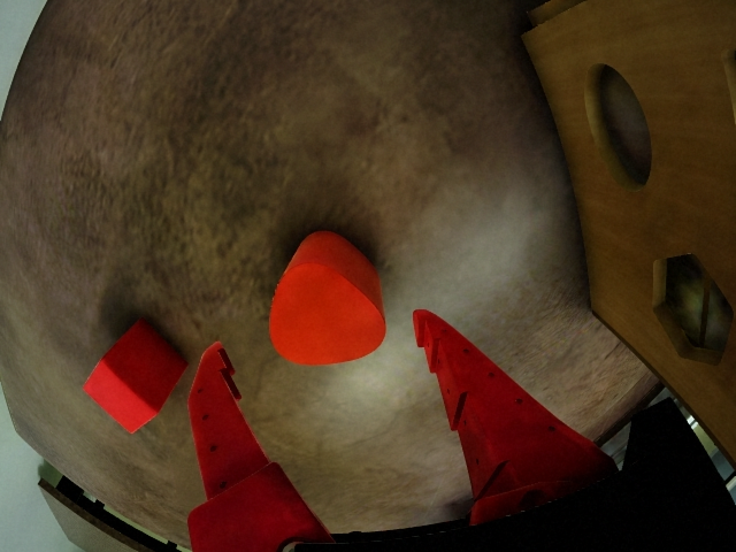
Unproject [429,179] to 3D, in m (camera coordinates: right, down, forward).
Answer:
(0.023, -0.036, 0.114)

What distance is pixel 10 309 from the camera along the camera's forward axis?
0.444ft

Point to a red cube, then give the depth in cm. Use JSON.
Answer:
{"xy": [146, 381], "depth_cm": 11.7}

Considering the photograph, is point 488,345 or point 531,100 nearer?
point 531,100

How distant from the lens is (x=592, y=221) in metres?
0.11

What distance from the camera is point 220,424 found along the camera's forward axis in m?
0.06

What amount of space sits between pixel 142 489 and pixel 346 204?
34.9cm

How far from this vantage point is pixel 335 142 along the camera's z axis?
10.8 centimetres

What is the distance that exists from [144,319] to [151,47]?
0.13 m

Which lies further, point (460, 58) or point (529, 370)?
point (529, 370)

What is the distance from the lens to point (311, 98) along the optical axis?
10.1 centimetres

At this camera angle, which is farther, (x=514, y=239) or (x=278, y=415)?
(x=278, y=415)

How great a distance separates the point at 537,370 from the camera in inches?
6.05

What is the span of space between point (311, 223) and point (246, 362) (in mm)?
78

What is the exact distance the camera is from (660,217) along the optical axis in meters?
0.07

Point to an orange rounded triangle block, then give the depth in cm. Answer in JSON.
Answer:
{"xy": [343, 293], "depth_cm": 9.3}

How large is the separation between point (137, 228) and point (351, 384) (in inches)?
4.99

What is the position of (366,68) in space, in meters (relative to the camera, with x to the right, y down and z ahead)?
(-0.001, -0.074, 0.097)

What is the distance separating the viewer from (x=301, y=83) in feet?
0.33
